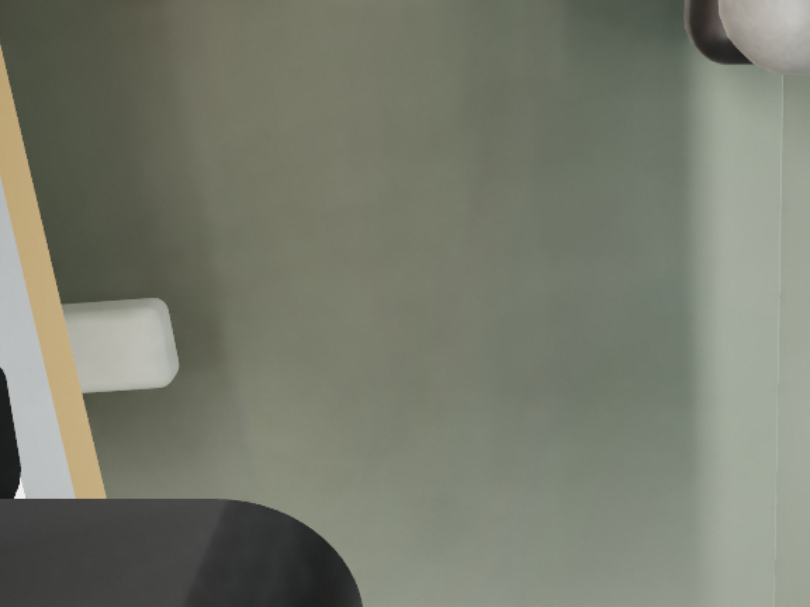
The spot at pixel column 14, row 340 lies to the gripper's left.
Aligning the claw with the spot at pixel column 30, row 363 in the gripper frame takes 9 cm left and 4 cm down.
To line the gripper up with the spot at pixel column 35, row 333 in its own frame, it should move 9 cm left and 4 cm down.
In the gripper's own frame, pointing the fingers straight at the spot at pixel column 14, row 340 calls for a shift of 9 cm left and 3 cm down.
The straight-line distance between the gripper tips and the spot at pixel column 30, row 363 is 15 cm.
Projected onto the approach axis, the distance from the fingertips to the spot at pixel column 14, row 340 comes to 10 cm.
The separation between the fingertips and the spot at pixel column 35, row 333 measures 15 cm.
